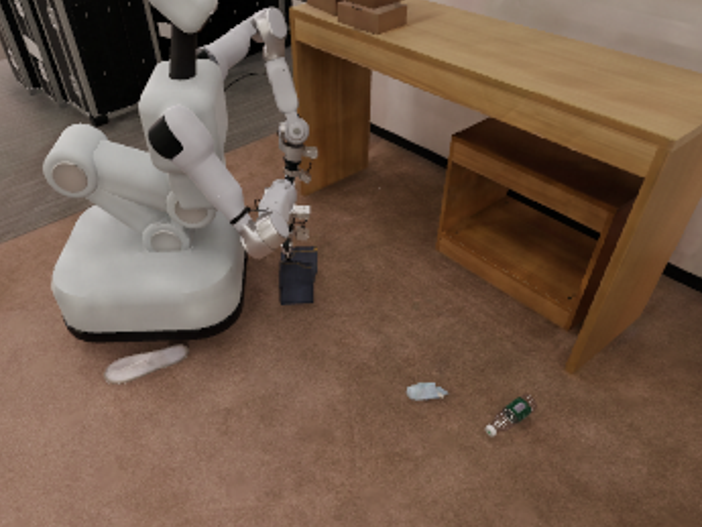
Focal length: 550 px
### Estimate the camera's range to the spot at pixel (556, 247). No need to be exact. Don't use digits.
two hundred ten centimetres

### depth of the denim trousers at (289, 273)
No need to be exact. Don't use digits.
two hundred four centimetres

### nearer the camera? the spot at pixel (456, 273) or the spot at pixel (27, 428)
the spot at pixel (27, 428)

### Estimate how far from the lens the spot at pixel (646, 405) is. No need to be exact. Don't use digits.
one hundred sixty-seven centimetres

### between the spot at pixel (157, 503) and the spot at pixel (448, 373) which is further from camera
the spot at pixel (448, 373)

